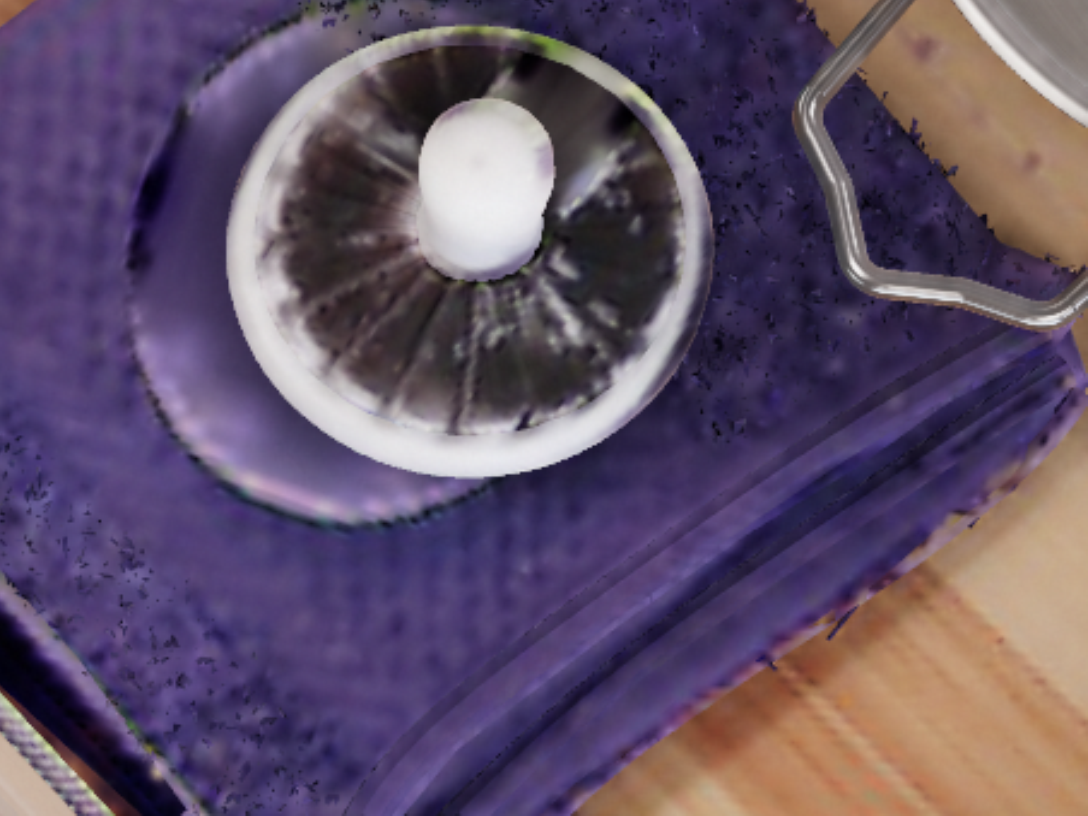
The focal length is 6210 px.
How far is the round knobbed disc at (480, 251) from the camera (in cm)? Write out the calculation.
Physical size ≈ 4.8 cm
Endpoints: (226, 251), (714, 251)
Size in the image = 714 − 226 = 488 px
Depth = focal length × physical size ÷ size in the image = 6210 × 4.8 ÷ 488 = 61.1 cm
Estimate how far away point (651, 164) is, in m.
0.610
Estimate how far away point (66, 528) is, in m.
0.611
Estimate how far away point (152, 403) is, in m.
0.616
